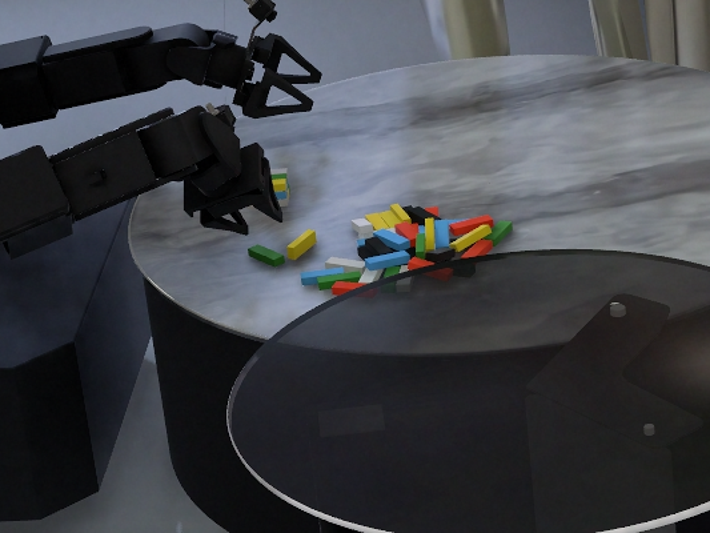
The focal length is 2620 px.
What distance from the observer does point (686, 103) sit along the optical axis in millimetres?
3451

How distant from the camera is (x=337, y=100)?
3.586 meters

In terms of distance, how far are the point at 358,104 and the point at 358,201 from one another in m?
0.324

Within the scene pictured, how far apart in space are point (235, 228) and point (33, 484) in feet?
1.302

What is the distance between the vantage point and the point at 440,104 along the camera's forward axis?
3.535 metres

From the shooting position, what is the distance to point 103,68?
344.9 cm

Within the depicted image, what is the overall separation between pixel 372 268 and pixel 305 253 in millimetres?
123

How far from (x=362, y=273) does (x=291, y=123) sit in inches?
19.82

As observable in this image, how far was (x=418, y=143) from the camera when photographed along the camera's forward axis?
11.227 ft

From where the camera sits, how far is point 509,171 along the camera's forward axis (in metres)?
3.310

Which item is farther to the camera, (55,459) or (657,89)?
(657,89)

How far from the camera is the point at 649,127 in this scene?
3.392 metres

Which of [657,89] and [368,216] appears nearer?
[368,216]

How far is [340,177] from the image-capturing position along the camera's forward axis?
334.6 cm

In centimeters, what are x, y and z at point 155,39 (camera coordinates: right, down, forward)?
(-26.3, -29.9, 344.0)

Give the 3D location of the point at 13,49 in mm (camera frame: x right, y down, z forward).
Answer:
(-456, -290, 3504)

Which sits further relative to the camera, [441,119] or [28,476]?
[441,119]
